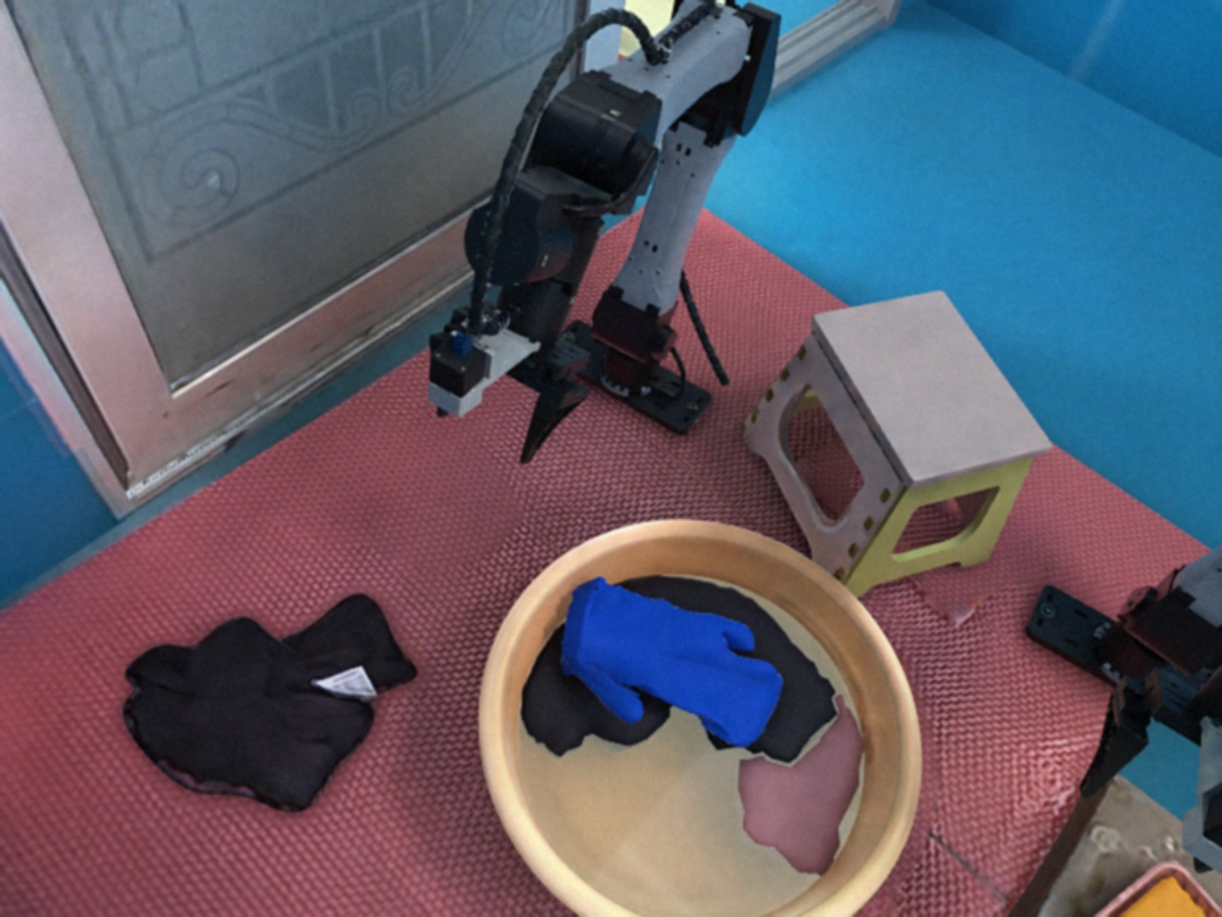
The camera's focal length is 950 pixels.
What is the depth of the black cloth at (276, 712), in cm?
91.7
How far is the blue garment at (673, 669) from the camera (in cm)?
84.4
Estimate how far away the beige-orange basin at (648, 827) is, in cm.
80.7
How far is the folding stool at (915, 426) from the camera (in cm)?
96.5
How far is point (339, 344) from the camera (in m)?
1.090
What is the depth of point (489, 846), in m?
0.834
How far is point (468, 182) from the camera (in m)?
1.110
